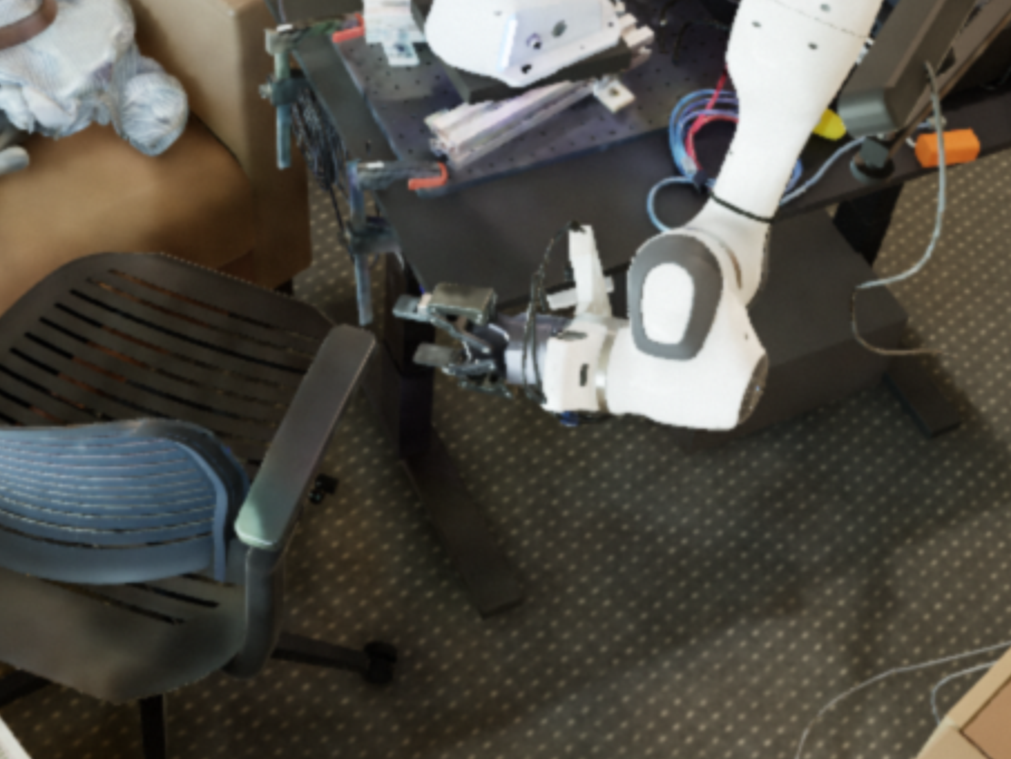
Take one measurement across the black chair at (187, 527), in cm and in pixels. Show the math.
Real span ≈ 58.1 cm
Edge pixels: (18, 299), (286, 660)
Span in the image = sqrt((286 - 18)^2 + (660 - 299)^2) = 450 px
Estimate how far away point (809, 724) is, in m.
2.059
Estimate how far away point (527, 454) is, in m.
2.291
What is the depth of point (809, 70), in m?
1.212
